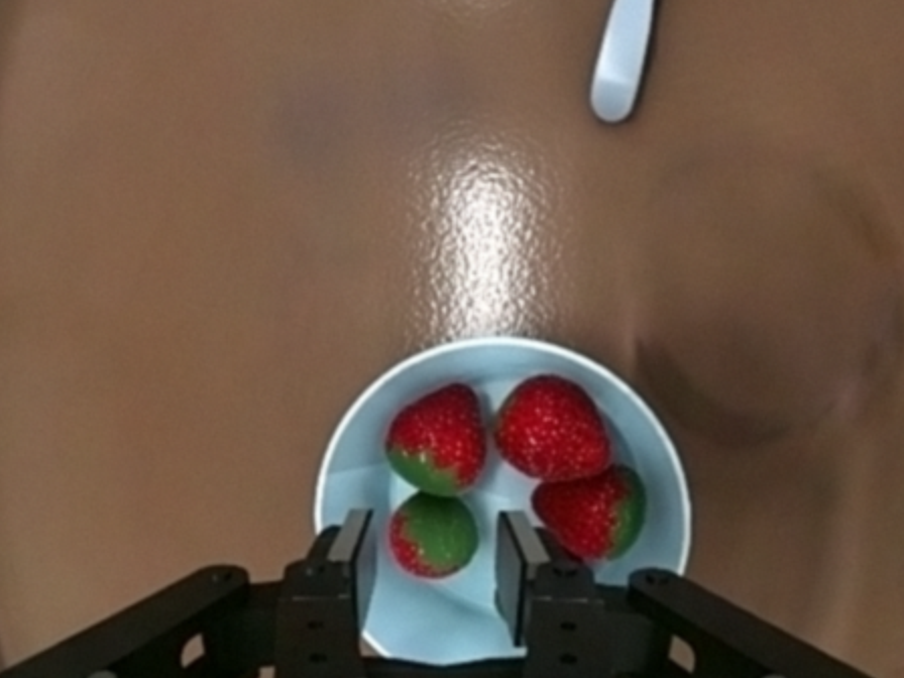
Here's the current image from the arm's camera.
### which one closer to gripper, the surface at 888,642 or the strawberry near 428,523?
the strawberry near 428,523

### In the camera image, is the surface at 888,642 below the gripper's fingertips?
yes

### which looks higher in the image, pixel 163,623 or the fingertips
the fingertips

